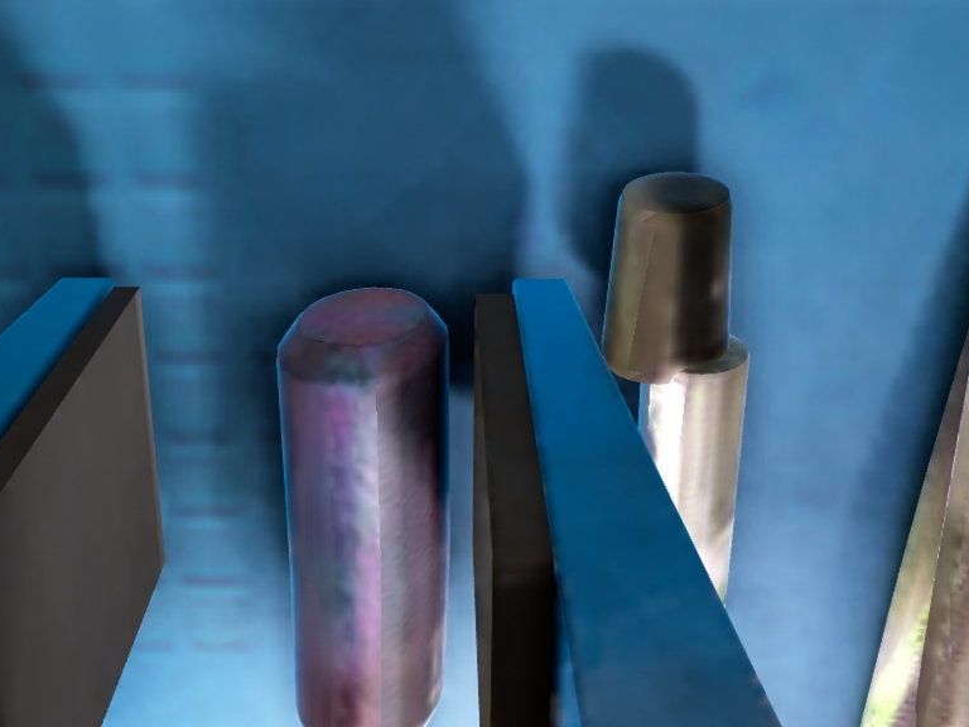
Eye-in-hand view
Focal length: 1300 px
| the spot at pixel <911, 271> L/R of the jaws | right |
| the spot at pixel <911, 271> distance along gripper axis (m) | 0.006 |
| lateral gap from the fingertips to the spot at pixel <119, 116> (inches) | 0.6 to the left |
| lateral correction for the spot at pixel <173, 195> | left |
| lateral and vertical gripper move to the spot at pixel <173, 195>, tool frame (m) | 0.011 to the left, then 0.017 up |
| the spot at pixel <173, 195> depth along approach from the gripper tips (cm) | 0.6 |
